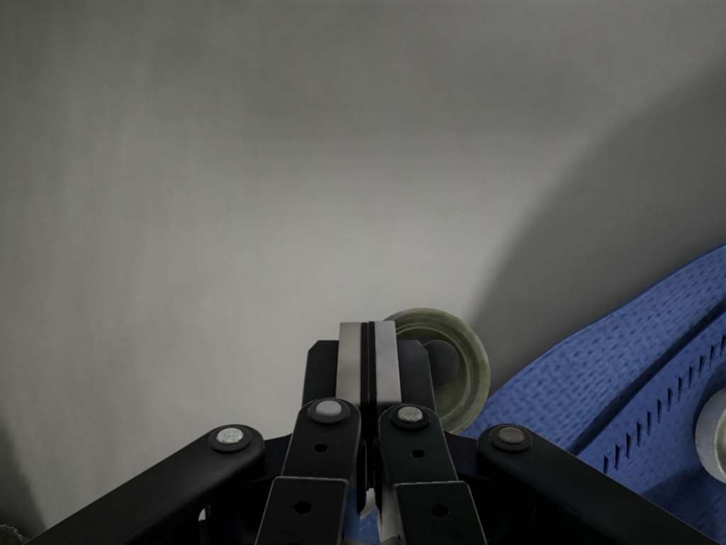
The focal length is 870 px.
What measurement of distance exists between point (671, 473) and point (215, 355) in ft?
0.495

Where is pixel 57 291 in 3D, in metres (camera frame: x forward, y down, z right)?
(0.294, 0.006, -0.103)

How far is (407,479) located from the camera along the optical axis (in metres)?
0.147

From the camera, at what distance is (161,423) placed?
0.290m

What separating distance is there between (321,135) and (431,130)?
0.038m

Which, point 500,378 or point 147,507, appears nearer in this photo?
point 147,507

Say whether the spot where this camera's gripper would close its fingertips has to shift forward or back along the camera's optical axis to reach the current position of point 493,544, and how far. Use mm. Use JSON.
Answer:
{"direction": "back", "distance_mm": 48}

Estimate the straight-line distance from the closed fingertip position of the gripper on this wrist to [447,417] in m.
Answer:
0.025

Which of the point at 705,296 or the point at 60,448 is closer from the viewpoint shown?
the point at 705,296

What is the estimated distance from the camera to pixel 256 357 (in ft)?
0.958

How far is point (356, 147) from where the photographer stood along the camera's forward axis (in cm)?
29.9

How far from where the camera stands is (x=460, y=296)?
11.60 inches

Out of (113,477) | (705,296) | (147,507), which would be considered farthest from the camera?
(113,477)

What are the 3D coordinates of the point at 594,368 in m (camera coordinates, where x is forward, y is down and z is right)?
(0.259, 0.029, 0.069)

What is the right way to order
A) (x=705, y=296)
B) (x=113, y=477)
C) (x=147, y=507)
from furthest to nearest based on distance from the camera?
(x=113, y=477) → (x=705, y=296) → (x=147, y=507)

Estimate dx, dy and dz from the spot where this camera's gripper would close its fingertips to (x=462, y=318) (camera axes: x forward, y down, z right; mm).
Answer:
(86, -4, 33)

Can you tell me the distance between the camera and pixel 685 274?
0.256m

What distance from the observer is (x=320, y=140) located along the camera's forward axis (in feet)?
0.983

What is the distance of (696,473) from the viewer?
0.910 ft

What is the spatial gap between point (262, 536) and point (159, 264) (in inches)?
7.12

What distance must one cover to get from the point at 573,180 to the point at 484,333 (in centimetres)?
6.1

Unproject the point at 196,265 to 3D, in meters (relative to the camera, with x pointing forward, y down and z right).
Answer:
(0.295, -0.003, -0.057)

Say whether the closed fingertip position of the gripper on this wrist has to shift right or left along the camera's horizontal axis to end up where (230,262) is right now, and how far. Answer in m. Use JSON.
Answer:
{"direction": "left", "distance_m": 0.046}

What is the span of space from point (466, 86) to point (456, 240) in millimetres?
54

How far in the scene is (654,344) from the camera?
264 mm

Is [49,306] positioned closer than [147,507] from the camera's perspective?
No

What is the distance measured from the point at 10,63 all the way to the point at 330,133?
0.113 metres
